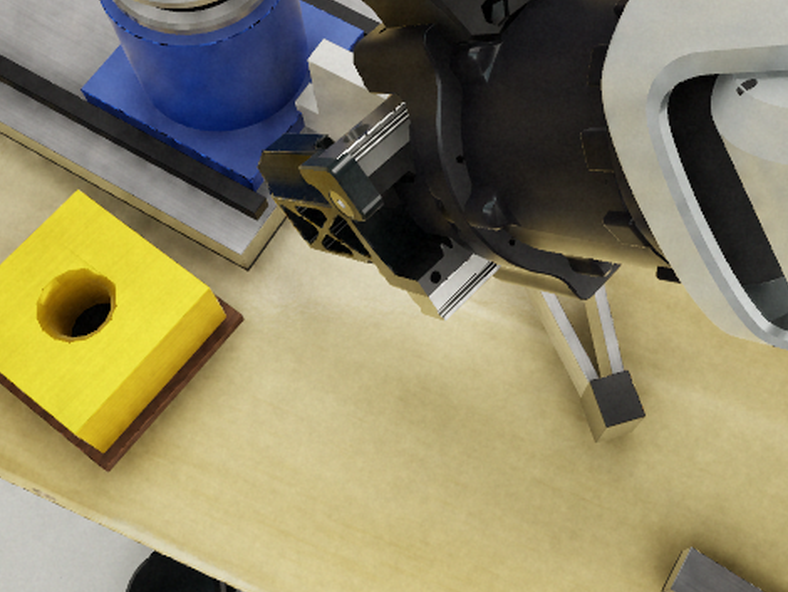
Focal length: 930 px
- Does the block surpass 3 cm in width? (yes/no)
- Yes.
